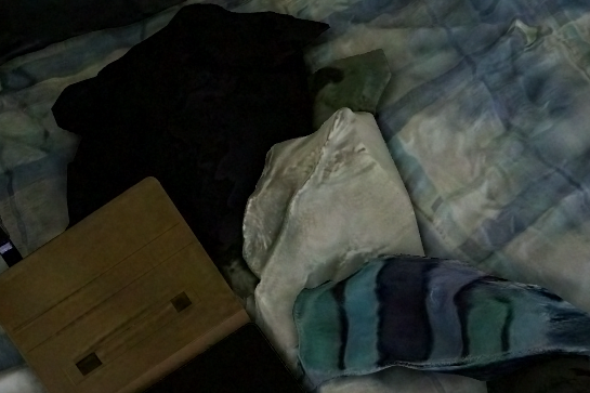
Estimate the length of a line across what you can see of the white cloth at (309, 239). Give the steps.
Actual span ~ 23.9 cm
Opposite edges: (252, 271), (405, 187)
Span in pixels = sqrt((405 - 252)**2 + (271 - 187)**2) = 175 px
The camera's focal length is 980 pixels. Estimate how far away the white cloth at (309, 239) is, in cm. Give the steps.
Distance = focal length * actual span / span in pixels = 980 * 23.9 / 175 = 133.8 cm
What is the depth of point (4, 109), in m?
1.614
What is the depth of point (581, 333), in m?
1.102
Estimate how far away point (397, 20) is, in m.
1.492
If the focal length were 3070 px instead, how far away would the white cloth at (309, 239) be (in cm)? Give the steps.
Distance = focal length * actual span / span in pixels = 3070 * 23.9 / 175 = 419.3 cm
